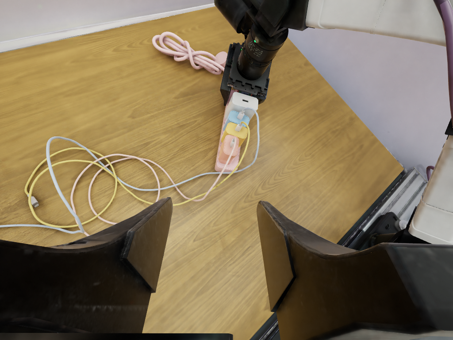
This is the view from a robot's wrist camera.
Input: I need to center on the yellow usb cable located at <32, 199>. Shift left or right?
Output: left
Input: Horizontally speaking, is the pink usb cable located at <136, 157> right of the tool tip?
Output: no
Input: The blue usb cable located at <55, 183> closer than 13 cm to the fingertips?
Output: no
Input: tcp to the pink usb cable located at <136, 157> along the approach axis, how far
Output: 7.8 in
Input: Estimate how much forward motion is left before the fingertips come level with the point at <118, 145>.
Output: 9.1 in
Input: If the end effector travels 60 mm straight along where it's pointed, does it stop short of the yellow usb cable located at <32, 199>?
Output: yes
